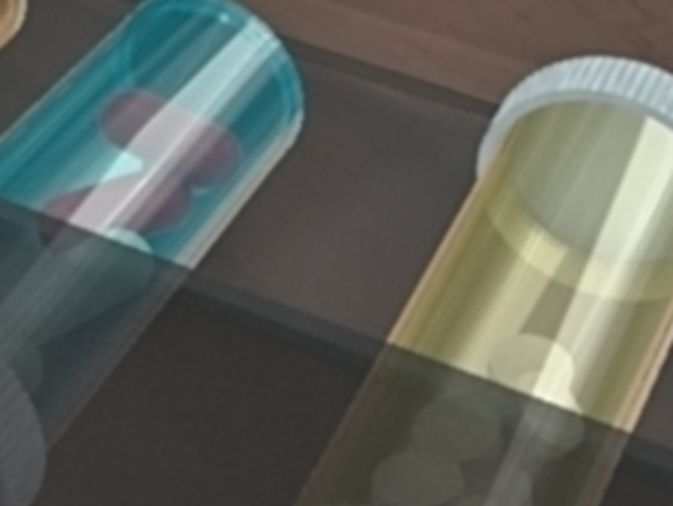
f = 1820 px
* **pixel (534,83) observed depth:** 18.3 centimeters
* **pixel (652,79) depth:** 17.9 centimeters
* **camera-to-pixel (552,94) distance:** 18.0 centimeters
